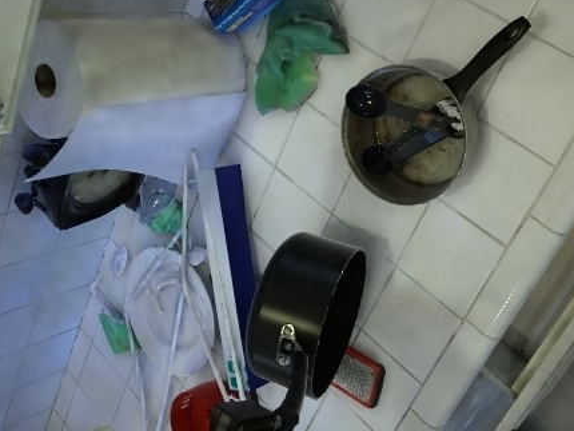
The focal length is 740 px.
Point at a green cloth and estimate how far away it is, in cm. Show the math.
Position in the image: (290, 68)
Endpoints: (254, 95), (332, 5)
Apparent span = √((332 - 254)² + (95 - 5)²) = 119 px
Real span ≈ 16.6 cm
Depth = focal length · real span / apparent span = 740 · 16.6 / 119 = 103.2 cm
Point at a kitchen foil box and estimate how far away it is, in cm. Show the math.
Position in the image: (228, 210)
Endpoints: (218, 166), (247, 392)
Apparent span = √((247 - 218)² + (392 - 166)²) = 228 px
Real span ≈ 31.7 cm
Depth = focal length · real span / apparent span = 740 · 31.7 / 228 = 102.9 cm
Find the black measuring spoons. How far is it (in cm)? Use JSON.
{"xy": [429, 122], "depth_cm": 83.8}
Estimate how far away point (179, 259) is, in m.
1.162
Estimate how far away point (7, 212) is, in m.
1.094
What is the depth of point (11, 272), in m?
1.174
